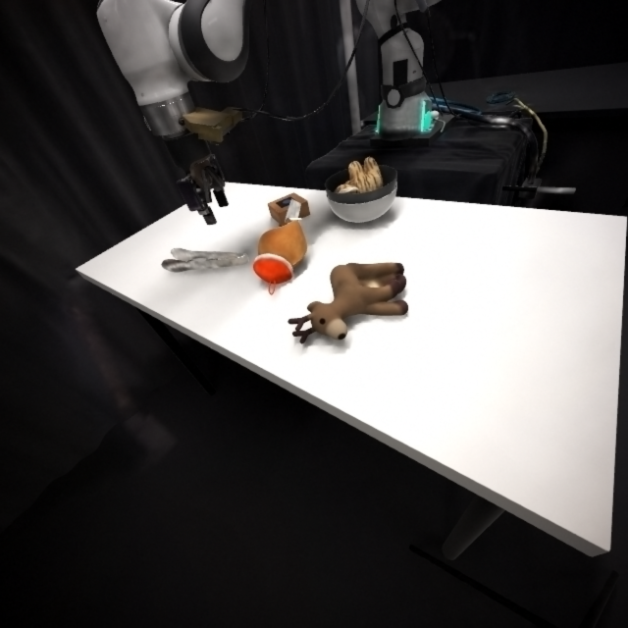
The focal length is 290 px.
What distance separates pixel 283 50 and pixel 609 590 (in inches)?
85.77

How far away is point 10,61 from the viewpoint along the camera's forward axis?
78.8 centimetres

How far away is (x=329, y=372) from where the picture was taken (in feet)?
1.445

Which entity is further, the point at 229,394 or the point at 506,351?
the point at 229,394

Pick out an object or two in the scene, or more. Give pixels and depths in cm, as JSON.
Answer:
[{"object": "grey bowl", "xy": [360, 211], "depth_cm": 67.8}]

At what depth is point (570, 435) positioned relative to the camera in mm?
322

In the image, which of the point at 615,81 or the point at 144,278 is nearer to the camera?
the point at 144,278

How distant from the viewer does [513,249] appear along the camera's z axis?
55.6 cm

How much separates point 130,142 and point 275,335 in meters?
1.016

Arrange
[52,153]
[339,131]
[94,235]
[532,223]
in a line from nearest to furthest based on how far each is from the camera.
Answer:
[532,223]
[52,153]
[94,235]
[339,131]

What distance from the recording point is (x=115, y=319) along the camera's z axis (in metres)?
1.184

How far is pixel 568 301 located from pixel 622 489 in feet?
2.735

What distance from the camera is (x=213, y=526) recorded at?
38.79 inches

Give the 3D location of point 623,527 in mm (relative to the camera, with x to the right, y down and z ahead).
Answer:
(837, 577, 795)

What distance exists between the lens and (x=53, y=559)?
3.304ft

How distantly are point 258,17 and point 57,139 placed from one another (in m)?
0.994

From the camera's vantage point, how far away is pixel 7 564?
1.024 m

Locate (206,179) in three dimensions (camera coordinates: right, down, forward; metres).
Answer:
(-0.216, -0.271, 0.590)
